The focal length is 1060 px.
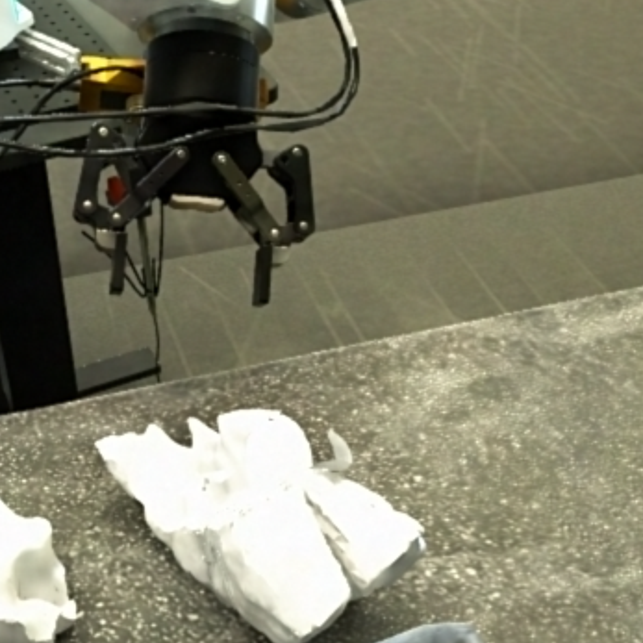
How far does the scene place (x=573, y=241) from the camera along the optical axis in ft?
7.906

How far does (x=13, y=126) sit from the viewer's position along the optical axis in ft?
3.529

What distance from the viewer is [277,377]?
2.442 ft

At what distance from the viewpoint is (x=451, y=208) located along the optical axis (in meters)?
2.496

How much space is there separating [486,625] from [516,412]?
0.177 metres

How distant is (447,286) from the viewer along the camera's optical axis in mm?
2266

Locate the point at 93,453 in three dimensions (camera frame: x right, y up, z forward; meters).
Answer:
(-0.149, -0.086, 0.677)

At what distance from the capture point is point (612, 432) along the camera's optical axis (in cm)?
71.6

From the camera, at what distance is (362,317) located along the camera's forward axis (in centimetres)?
217.2

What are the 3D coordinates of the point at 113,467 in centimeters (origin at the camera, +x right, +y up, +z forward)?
(-12.3, -8.7, 61.7)

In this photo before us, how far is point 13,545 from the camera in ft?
1.733

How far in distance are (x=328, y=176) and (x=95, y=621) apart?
2102 mm

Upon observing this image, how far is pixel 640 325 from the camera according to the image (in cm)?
80.7

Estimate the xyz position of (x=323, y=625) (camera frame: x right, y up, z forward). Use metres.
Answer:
(0.000, -0.149, 0.518)
